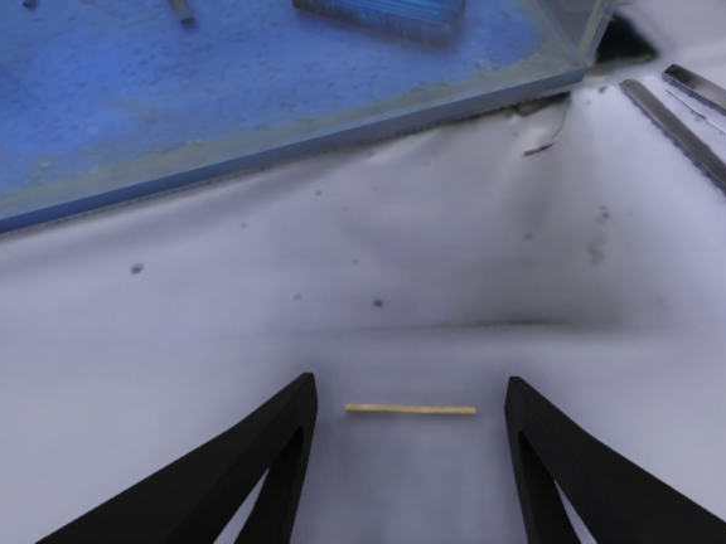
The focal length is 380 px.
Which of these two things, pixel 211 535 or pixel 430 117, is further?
pixel 430 117

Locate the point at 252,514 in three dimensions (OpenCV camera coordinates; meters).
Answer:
(-0.025, 0.057, 0.093)

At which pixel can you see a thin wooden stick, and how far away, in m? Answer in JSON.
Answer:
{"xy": [416, 409], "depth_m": 0.119}

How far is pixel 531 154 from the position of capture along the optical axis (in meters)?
0.150

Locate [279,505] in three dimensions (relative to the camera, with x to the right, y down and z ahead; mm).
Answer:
(-19, 56, 93)

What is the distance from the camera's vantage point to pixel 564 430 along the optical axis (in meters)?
0.073

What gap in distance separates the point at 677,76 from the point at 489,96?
85 mm

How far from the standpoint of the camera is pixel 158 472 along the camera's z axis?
6.6 cm

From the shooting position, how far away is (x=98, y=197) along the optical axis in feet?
0.535

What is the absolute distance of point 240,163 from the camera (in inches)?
6.39

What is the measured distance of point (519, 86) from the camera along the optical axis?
15.5 cm

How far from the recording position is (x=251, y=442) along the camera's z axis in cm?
7.5

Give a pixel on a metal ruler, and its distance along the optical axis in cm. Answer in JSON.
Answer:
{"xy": [668, 122], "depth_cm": 14.5}

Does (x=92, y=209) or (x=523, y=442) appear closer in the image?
(x=523, y=442)

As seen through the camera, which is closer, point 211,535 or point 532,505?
point 211,535

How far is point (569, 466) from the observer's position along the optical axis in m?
0.066

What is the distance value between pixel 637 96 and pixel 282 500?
20.0 cm

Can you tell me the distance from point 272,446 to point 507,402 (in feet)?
0.216
